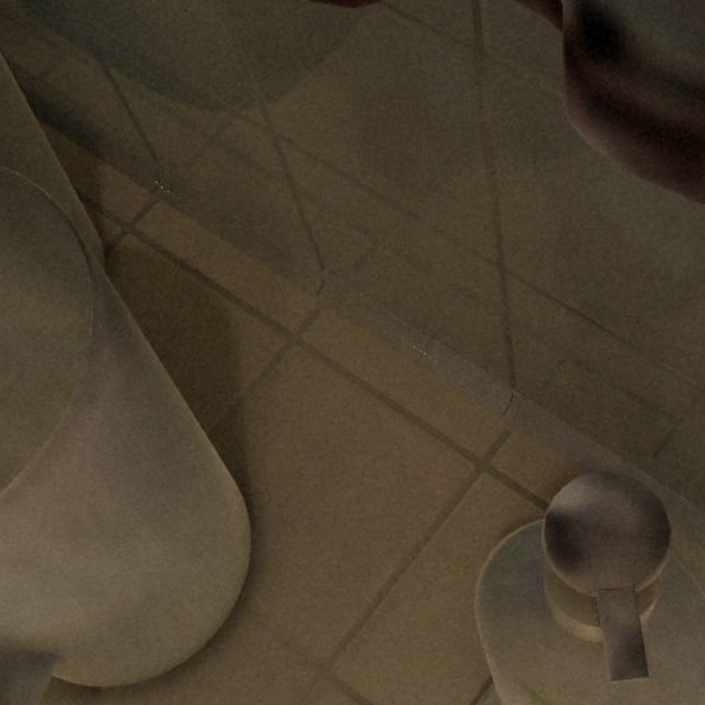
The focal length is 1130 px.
Relative to the camera, the soap bottle @ (613, 654) sits at a depth of 0.26 meters.
The distance of the point at (254, 349) from the soap bottle @ (613, 654) is about 0.31 meters.
The distance between the lens and the point at (324, 79) is 0.39 meters.
distance from the point at (621, 357) to the point at (379, 568) is roughly 0.15 meters
The Euclidean distance from the point at (253, 501) to the point at (289, 140) measures 0.16 meters.
